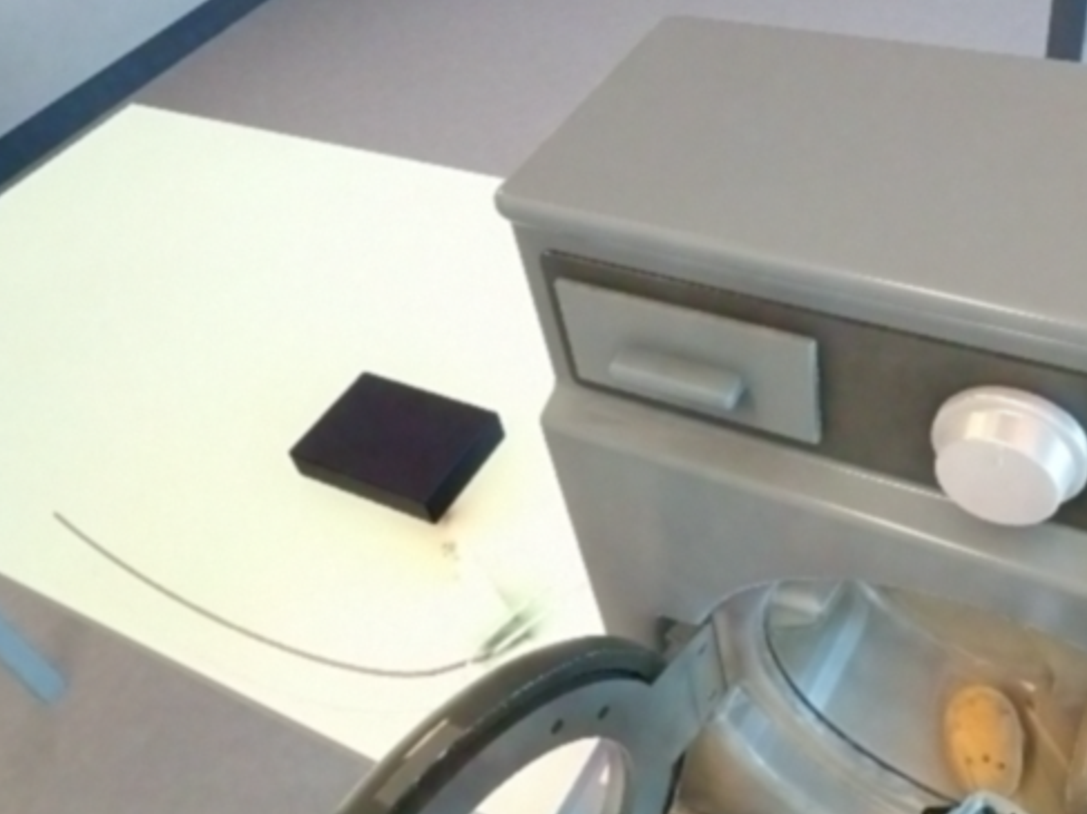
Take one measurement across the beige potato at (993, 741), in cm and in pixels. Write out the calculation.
Physical size ≈ 4.0 cm
Endpoints: (944, 741), (1021, 741)
Apparent size = 1021 − 944 = 77 px
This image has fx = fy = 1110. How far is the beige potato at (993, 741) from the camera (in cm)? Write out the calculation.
Distance = focal length × physical size / apparent size = 1110 × 4.0 / 77 = 57.7 cm
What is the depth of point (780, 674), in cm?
59.4
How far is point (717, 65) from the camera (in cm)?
44.1
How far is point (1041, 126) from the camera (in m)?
0.382
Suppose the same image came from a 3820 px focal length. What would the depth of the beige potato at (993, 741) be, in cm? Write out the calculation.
Distance = focal length × physical size / apparent size = 3820 × 4.0 / 77 = 198.4 cm
